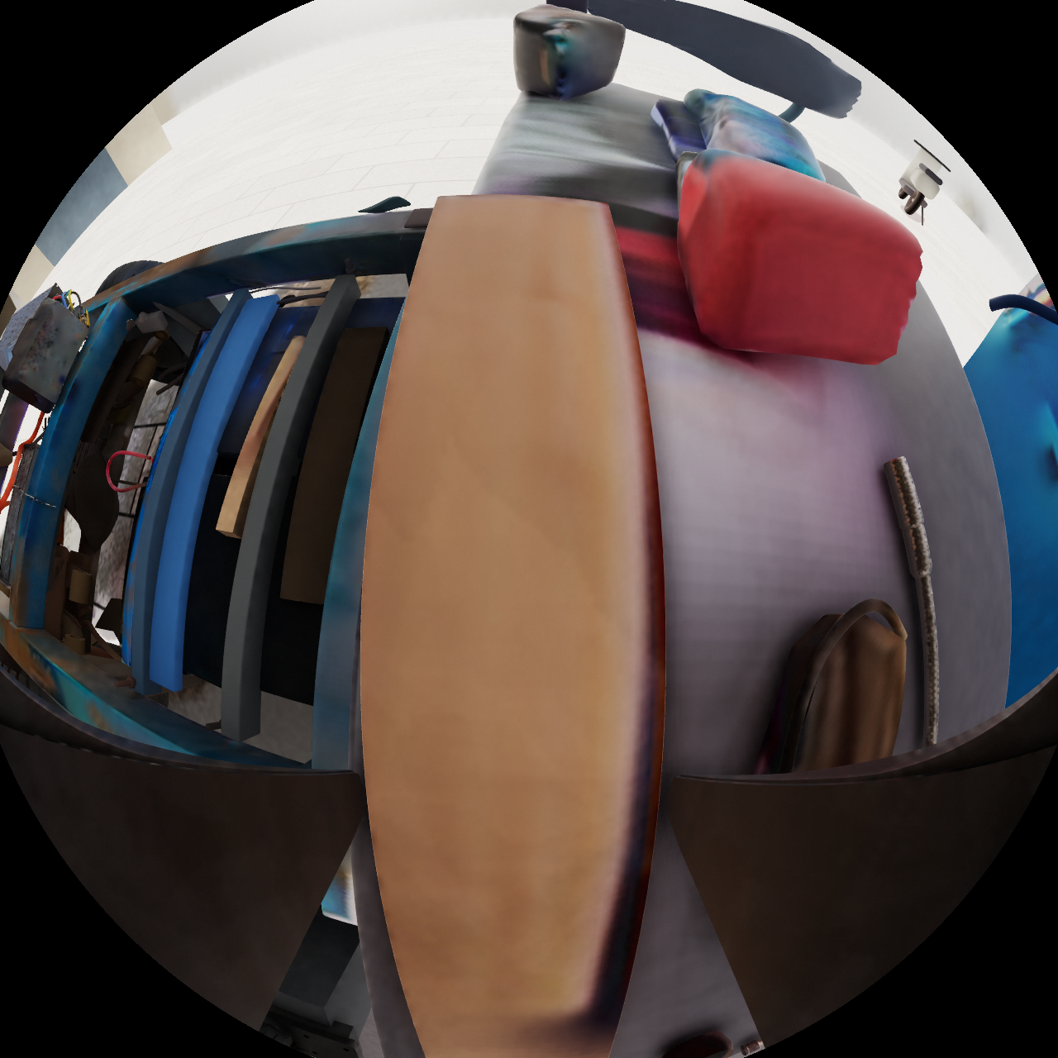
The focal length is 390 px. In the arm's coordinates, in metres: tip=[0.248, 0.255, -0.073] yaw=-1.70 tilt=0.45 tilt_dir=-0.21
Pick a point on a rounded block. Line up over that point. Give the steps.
Rounded block: pixel (559, 83)
Going straight down, the gripper lands at: (514, 793)
Error right in the image ≈ 0.025 m
Error up in the image ≈ 0.390 m
Image right, in the arm's axes = (cos(yaw), sin(yaw)) = (cos(-1.70), sin(-1.70)) = (-0.129, -0.992)
Image up, in the arm's axes = (-sin(yaw), cos(yaw)) = (0.992, -0.129)
Move = error right × image right + error up × image up = 0.025 × (-0.129, -0.992) + 0.390 × (0.992, -0.129) = (0.384, -0.075) m
Target = tip + move = (0.248, 0.255) + (0.384, -0.075) = (0.632, 0.180) m
Distance to move = √(0.384² + (-0.075)²) = 0.391 m
Lined up to begin with (within 0.02 m)? 0.391 ≥ 0.02, so no
